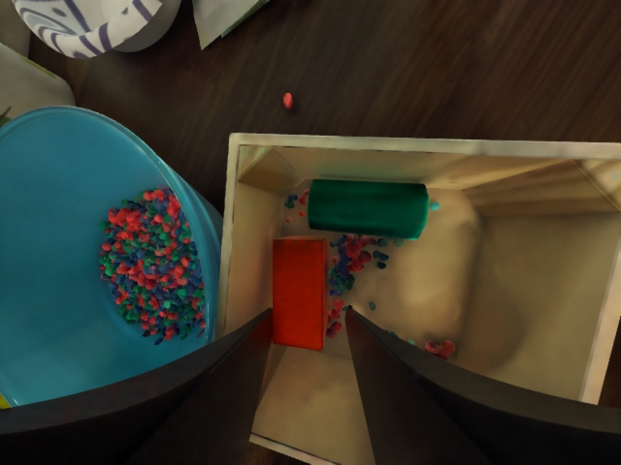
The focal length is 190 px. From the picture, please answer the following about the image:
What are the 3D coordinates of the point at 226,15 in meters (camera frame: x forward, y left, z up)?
(0.131, 0.058, 0.151)

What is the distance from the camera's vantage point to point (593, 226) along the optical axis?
0.059 m

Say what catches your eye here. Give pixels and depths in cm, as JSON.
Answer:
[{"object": "green cylinder block", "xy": [337, 201], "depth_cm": 9.9}, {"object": "orange-red block", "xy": [310, 302], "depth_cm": 10.1}]

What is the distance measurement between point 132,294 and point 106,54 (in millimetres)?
206

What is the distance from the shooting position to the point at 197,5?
0.138m

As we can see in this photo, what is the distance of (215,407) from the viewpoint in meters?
0.048

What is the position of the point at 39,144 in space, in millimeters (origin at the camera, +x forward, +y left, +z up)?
(105, 151, 49)

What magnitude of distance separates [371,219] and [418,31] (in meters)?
0.121

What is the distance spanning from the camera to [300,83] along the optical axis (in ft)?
0.425

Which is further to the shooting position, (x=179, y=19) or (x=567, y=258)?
(x=179, y=19)

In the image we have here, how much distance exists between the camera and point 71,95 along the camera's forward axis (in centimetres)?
17.0

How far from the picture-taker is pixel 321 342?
100 millimetres

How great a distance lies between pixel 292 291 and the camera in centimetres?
10.3

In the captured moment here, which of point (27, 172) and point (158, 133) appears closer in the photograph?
point (27, 172)

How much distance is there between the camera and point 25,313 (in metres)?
0.127

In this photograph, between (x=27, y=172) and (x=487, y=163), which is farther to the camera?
(x=27, y=172)

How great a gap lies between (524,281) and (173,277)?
0.688ft

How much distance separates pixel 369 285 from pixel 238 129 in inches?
5.79
